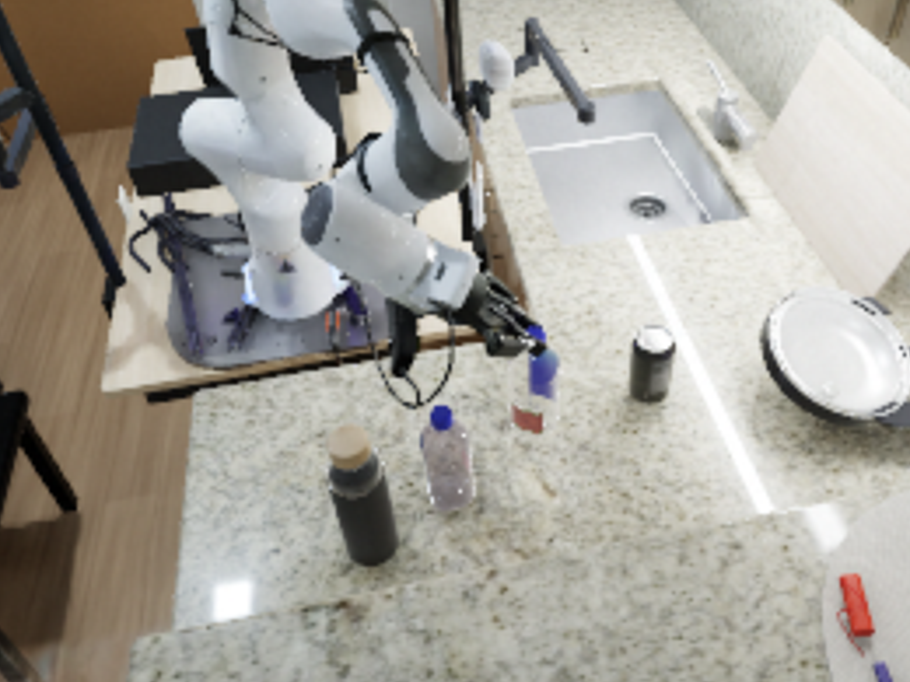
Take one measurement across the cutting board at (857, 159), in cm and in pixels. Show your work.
Actual span ≈ 30.2 cm
Endpoints: (794, 227), (906, 108)
Apparent span = sqrt((906 - 794)^2 + (227 - 108)^2) = 163 px
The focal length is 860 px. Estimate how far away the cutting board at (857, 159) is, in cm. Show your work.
Depth = focal length * actual span / apparent span = 860 * 30.2 / 163 = 159.3 cm
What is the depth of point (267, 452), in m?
1.288
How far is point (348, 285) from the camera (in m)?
1.591
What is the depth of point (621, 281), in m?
1.544
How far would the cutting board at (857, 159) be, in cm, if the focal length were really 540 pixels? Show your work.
Depth = focal length * actual span / apparent span = 540 * 30.2 / 163 = 100.0 cm
